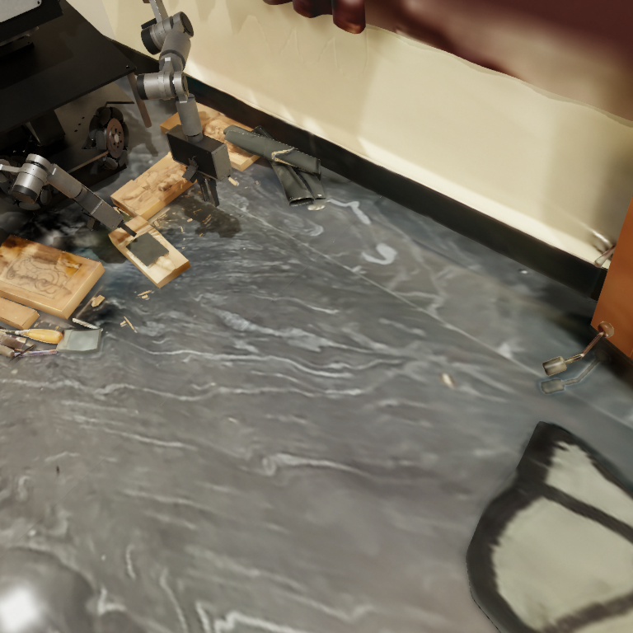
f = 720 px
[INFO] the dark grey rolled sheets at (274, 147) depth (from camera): 2.01 m
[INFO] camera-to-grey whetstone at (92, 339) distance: 1.73 m
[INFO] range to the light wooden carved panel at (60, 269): 1.86 m
